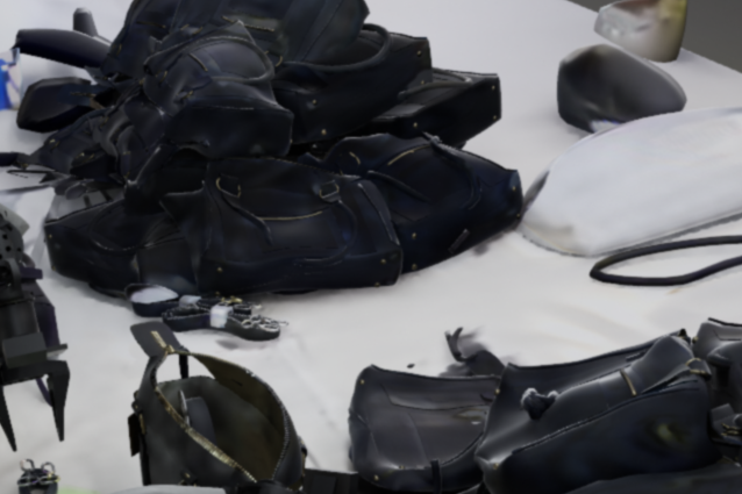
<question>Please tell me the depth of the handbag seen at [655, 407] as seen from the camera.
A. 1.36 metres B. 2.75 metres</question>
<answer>A</answer>
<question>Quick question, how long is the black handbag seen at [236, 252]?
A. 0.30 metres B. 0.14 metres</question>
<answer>A</answer>
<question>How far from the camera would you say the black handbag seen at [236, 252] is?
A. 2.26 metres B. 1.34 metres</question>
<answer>A</answer>
